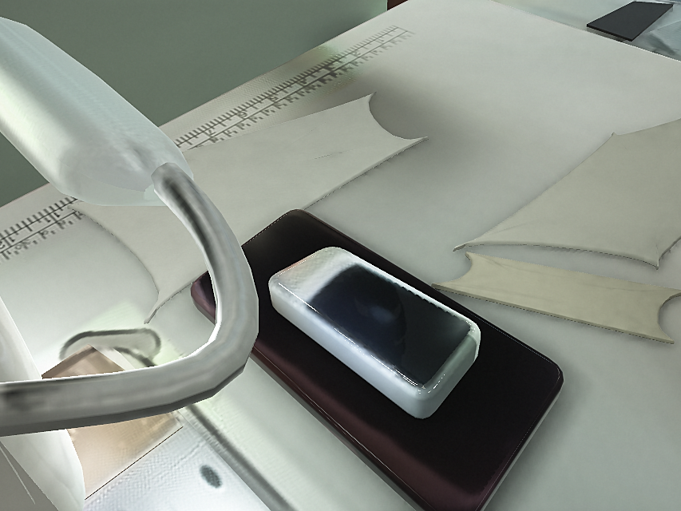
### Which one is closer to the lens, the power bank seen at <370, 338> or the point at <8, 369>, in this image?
point at <8, 369>

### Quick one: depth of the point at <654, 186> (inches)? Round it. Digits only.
13

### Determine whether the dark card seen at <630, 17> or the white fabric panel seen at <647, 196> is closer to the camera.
white fabric panel

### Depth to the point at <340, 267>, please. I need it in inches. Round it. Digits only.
10

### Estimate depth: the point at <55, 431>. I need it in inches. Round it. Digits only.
5

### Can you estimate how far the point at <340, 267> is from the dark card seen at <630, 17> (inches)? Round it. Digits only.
15

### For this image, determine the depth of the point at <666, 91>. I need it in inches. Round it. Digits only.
16

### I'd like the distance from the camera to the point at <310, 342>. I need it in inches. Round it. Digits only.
10

